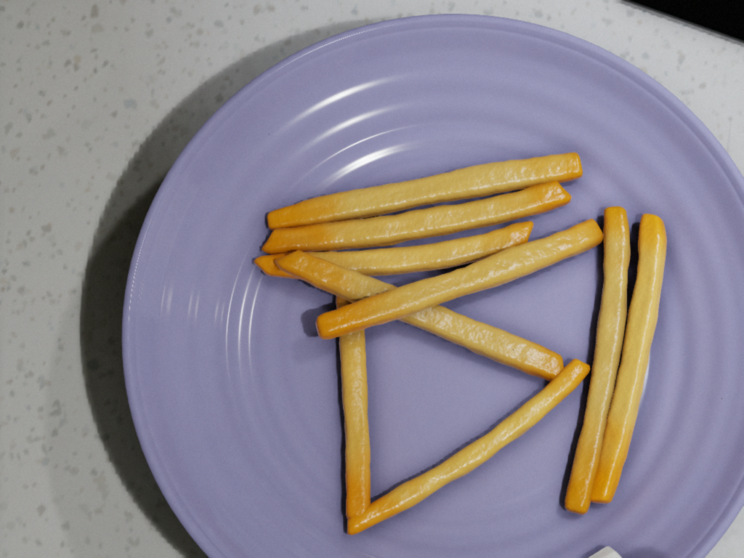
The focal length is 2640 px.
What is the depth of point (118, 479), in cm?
83.1
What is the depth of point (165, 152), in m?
0.85
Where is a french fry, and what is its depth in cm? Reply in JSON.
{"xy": [612, 232], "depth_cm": 79.2}
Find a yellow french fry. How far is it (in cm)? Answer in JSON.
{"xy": [540, 172], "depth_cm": 79.7}
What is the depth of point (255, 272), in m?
0.80
